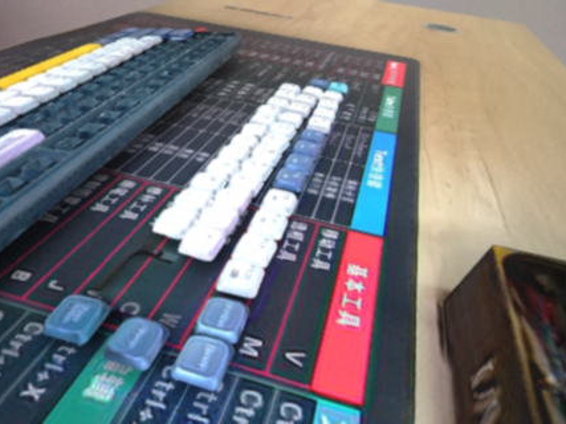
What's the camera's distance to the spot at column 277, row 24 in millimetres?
About 595 millimetres from the camera.
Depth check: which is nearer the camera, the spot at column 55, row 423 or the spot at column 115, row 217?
That's the spot at column 55, row 423.
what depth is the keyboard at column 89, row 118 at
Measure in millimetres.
It's roughly 235 millimetres from the lens.
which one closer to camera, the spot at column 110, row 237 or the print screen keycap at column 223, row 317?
The print screen keycap at column 223, row 317 is nearer the lens.
